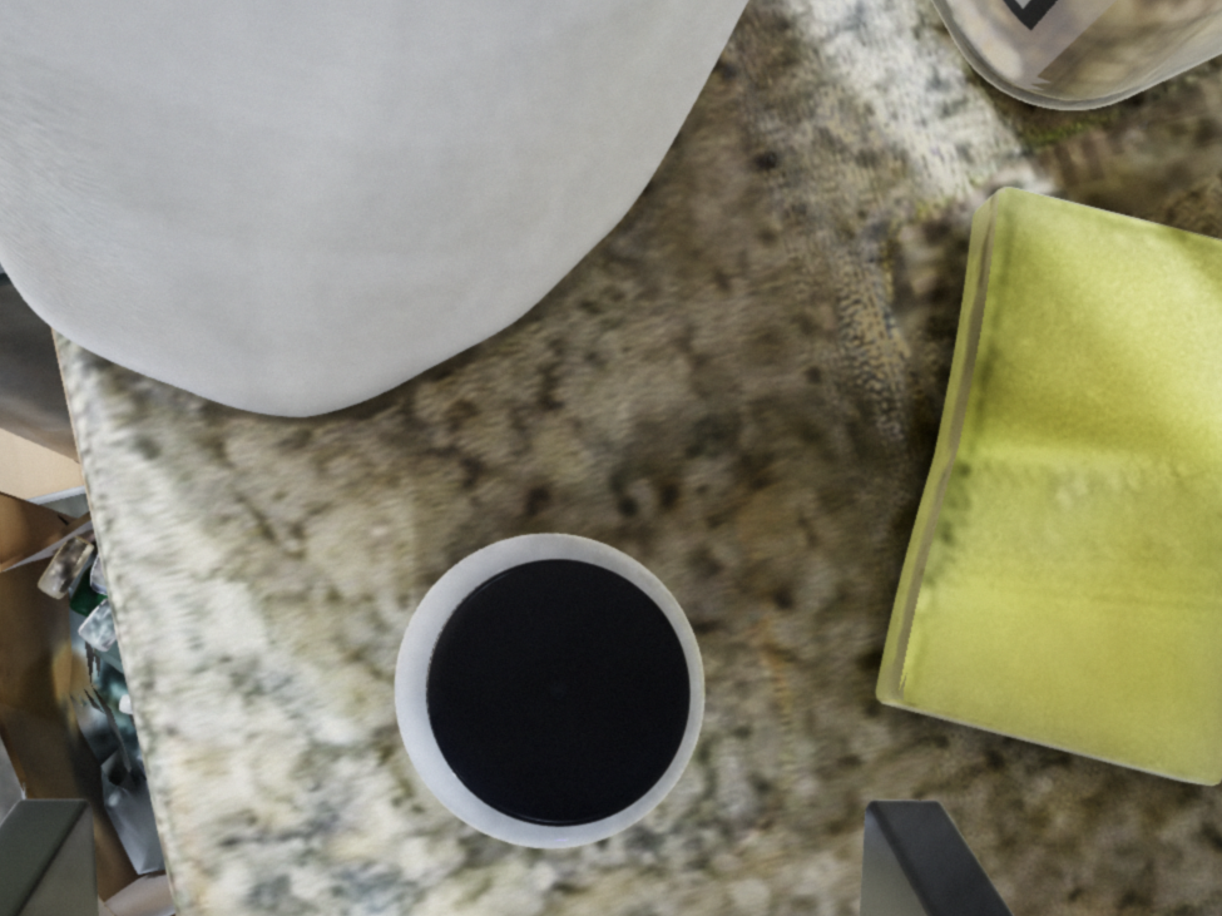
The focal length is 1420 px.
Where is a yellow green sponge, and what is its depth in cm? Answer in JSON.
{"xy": [1139, 515], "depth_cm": 29.6}
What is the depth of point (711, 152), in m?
0.328
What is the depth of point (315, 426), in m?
0.317
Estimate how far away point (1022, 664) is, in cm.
29.1
